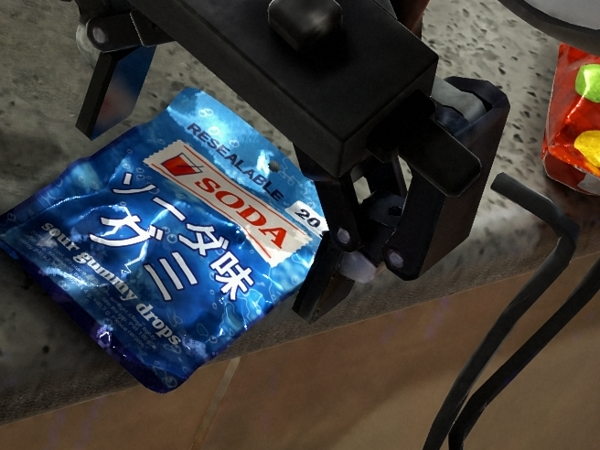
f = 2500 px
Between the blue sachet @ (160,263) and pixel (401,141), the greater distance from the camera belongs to the blue sachet @ (160,263).
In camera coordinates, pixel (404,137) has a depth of 60 centimeters.
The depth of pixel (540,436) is 111 centimeters.
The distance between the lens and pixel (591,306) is 103 centimeters.
